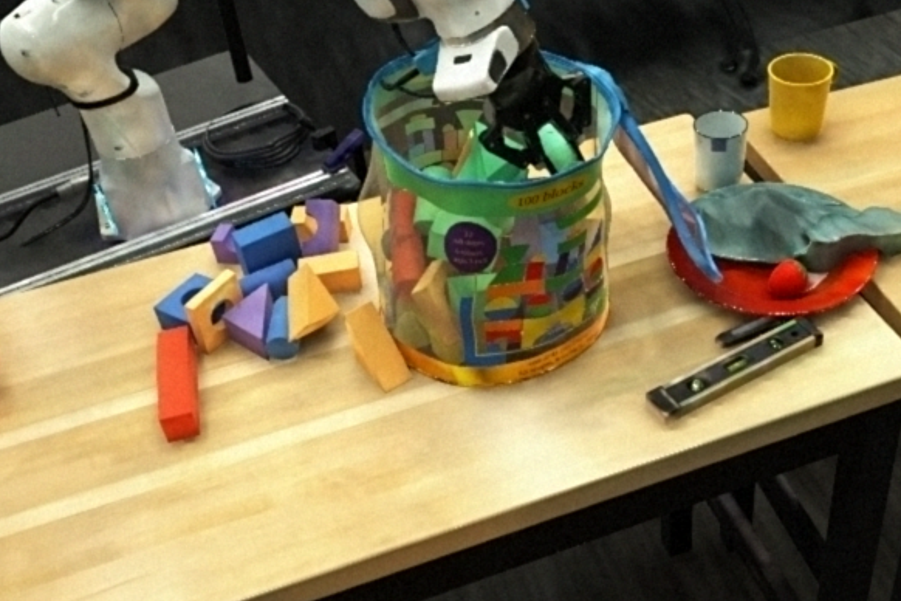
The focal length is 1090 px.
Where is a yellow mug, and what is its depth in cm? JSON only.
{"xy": [794, 76], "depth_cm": 159.9}
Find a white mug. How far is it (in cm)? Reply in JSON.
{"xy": [725, 155], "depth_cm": 145.2}
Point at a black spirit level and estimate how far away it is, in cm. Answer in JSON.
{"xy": [678, 398], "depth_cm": 118.6}
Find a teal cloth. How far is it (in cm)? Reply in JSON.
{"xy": [830, 237], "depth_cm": 132.4}
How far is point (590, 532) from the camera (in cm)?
119.4
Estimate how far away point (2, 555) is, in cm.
111.8
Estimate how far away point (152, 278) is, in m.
1.46
